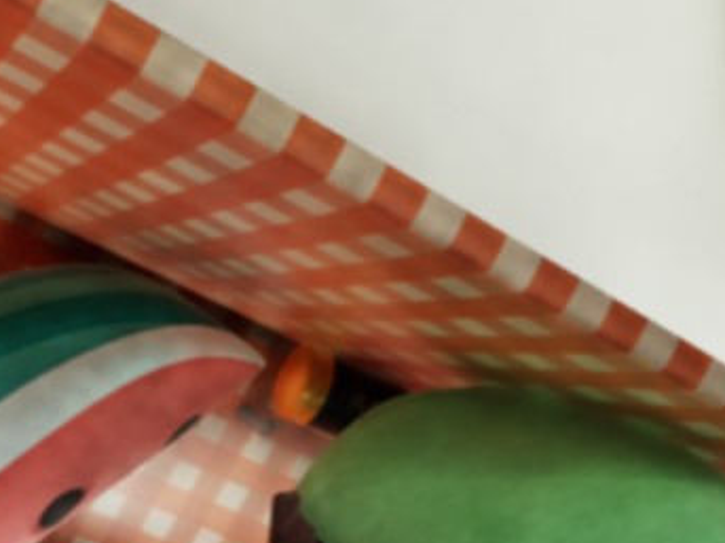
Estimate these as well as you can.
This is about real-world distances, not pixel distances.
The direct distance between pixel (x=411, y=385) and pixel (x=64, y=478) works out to 2.8 inches.
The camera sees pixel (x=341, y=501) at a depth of 5.7 inches.
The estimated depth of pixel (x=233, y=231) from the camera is 5.5 inches.
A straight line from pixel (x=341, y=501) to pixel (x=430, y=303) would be 1.2 inches long.
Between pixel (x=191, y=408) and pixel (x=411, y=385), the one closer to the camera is pixel (x=191, y=408).
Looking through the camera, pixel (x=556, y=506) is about 5.4 inches away.
